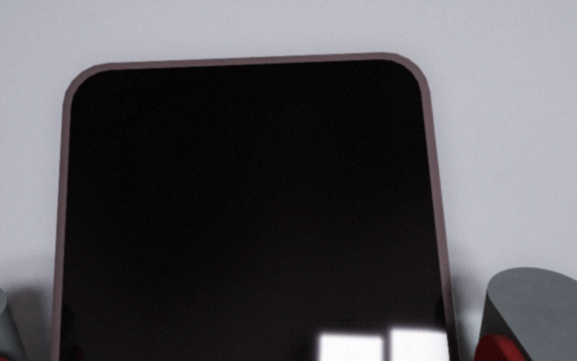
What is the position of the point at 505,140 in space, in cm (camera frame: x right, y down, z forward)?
(6.2, -1.2, 15.4)

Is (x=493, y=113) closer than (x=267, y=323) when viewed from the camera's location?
No

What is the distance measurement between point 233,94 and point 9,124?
3.03 inches

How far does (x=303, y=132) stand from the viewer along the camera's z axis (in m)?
0.125

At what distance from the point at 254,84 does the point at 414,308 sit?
63 mm

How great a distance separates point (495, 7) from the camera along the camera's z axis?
0.537ft

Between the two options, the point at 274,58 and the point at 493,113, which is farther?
the point at 493,113

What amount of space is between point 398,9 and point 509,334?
0.357 feet

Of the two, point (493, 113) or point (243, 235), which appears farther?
point (493, 113)

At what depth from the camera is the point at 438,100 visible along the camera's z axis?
157mm

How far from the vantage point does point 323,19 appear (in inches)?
6.50

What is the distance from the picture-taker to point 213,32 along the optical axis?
165 millimetres

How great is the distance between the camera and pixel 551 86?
0.157 meters

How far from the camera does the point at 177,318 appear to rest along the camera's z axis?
0.114m

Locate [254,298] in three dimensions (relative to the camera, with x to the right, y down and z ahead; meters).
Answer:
(-0.007, 0.025, 0.115)

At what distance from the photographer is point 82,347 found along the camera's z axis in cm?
11.3

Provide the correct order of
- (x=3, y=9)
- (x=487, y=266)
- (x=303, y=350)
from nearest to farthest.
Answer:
(x=303, y=350), (x=487, y=266), (x=3, y=9)

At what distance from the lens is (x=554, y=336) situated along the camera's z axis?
0.087 meters

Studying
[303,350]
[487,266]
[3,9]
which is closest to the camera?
[303,350]

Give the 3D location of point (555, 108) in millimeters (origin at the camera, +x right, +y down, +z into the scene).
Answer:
(77, -21, 155)

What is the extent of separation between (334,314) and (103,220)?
55 millimetres

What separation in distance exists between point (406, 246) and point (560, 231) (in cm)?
5.7

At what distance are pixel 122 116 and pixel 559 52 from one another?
0.126 meters
